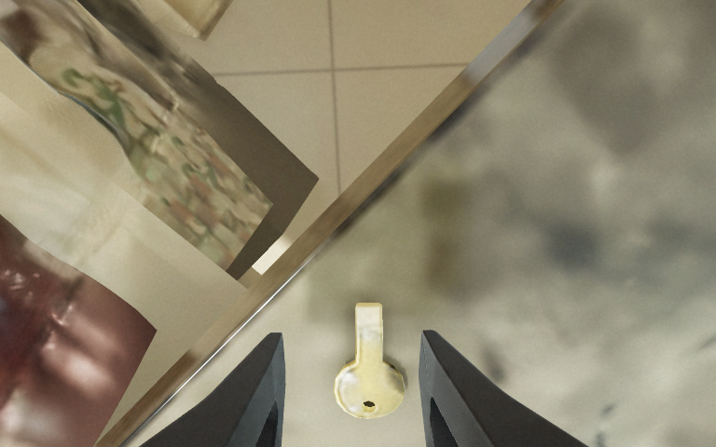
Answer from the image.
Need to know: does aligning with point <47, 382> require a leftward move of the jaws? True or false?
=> True
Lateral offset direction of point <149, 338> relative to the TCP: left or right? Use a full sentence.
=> With the gripper as reference, point <149, 338> sits to the left.
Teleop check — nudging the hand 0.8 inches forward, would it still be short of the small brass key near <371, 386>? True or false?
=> False
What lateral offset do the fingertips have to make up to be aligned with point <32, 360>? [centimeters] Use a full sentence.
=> Centering the tool tip on point <32, 360> calls for a sideways translation of 22.6 centimeters left.
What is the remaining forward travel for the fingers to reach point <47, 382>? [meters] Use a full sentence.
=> In the gripper's forward direction, the gap from the tips to point <47, 382> measures 0.186 meters.
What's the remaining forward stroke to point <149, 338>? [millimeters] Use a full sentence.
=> Point <149, 338> lies ahead of the gripper tips, along the gripper axis, by 276 millimeters.
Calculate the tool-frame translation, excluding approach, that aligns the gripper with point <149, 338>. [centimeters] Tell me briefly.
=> The gripper should go 18.1 centimeters left and 22.4 centimeters down.
